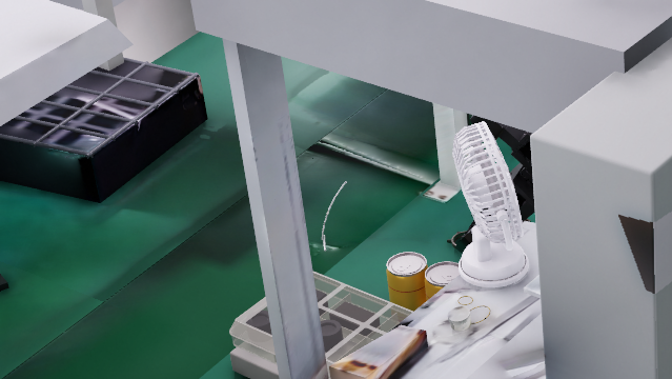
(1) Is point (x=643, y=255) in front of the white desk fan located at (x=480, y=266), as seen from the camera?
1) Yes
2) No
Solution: 1
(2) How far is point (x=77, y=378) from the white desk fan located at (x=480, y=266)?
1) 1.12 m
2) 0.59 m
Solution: 2
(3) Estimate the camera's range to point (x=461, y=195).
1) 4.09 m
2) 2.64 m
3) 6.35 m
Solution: 2
